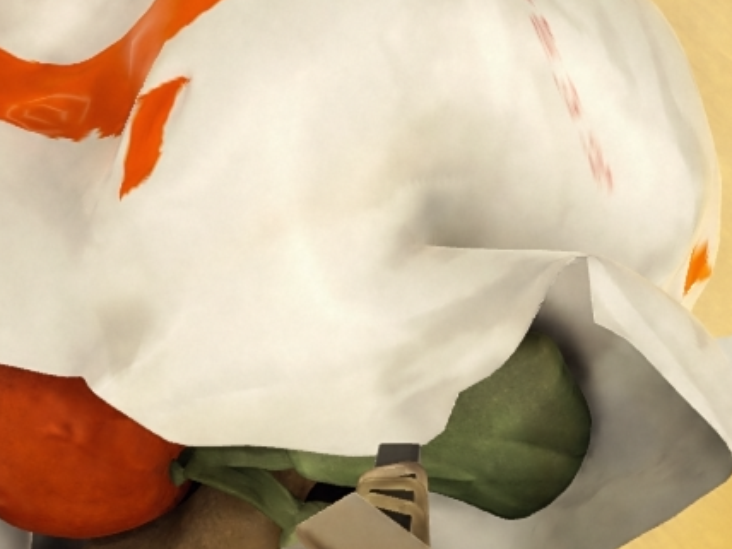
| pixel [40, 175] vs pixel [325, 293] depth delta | 3.6 centimeters |
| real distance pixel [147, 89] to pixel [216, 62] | 1.7 centimeters |
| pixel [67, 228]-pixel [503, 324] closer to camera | Pixel [503, 324] |
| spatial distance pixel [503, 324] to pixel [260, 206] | 5.9 centimeters |
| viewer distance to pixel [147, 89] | 22.4 centimeters |
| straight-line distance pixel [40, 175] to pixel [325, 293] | 8.7 centimeters |
